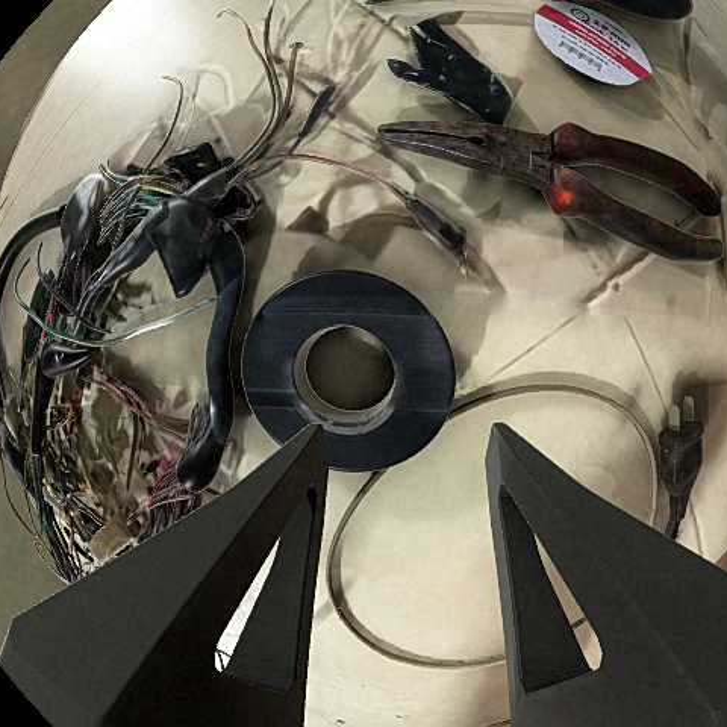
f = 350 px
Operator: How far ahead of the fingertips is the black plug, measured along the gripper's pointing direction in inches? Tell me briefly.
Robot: Still 0.7 inches.
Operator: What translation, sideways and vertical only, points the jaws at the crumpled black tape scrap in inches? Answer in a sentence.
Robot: Move the gripper 0.4 inches to the right and 4.7 inches up.
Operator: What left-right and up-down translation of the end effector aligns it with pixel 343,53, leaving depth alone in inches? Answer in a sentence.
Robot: Slide 1.2 inches to the left and 4.9 inches up.
